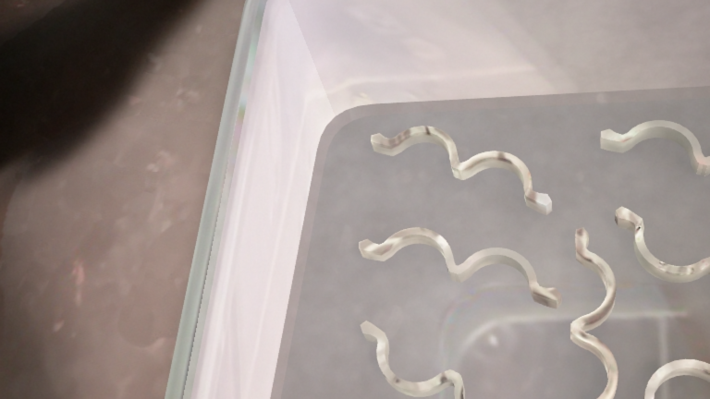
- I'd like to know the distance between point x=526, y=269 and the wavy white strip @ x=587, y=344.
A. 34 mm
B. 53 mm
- A.
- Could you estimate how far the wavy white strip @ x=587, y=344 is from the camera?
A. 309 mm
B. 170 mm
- A.
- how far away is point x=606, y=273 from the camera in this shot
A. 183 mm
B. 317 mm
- B.
